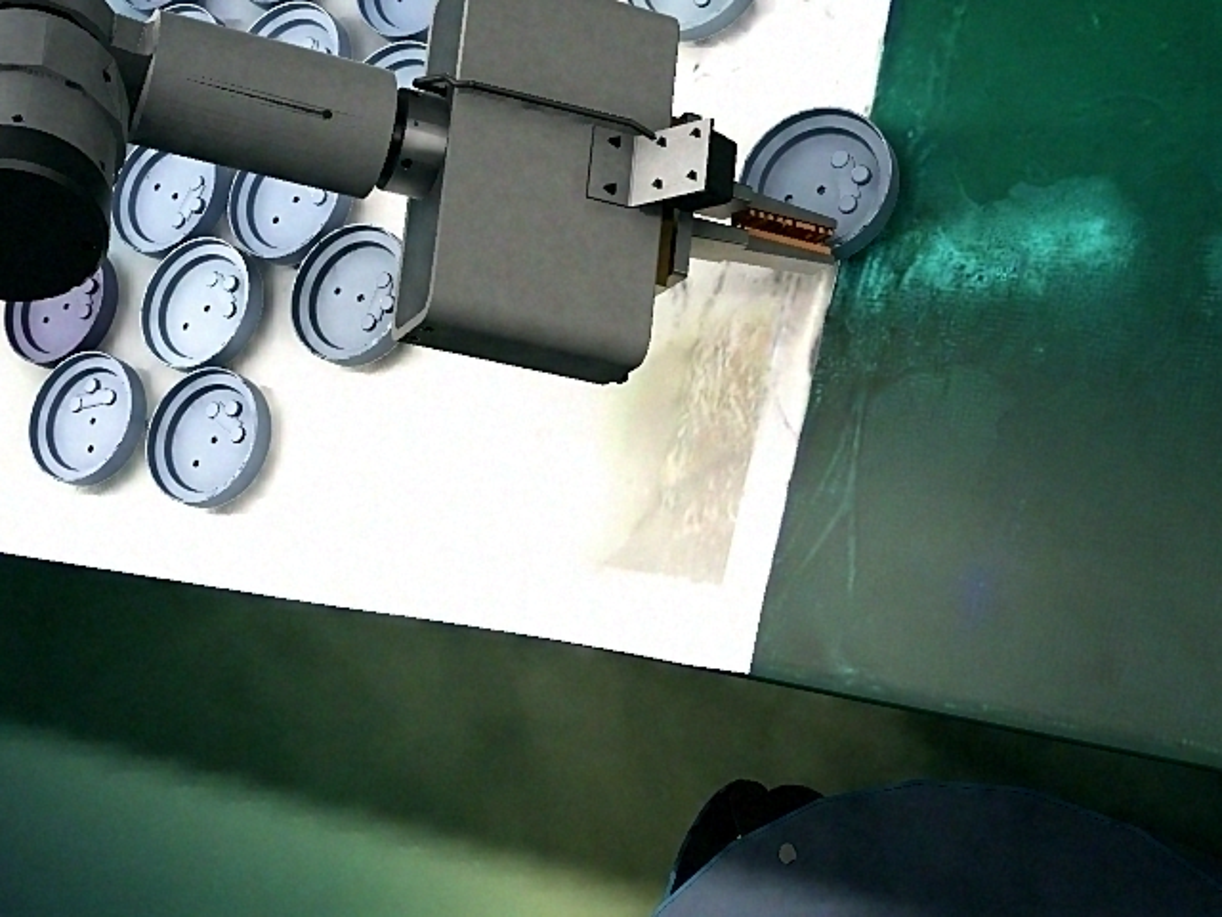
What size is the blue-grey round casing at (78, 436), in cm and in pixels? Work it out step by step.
Physical size ≈ 6.5 cm
Edges: (57, 480), (117, 359)
Size in the image = √((117 − 57)² + (480 − 359)²) = 135 px
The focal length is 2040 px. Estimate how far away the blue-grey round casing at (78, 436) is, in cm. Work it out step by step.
Depth = focal length × physical size / size in the image = 2040 × 6.5 / 135 = 98.2 cm
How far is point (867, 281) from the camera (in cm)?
80.1
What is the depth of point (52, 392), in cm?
98.2
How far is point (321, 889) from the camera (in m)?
1.748
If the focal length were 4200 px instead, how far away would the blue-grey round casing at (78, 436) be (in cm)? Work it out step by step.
Depth = focal length × physical size / size in the image = 4200 × 6.5 / 135 = 202.2 cm
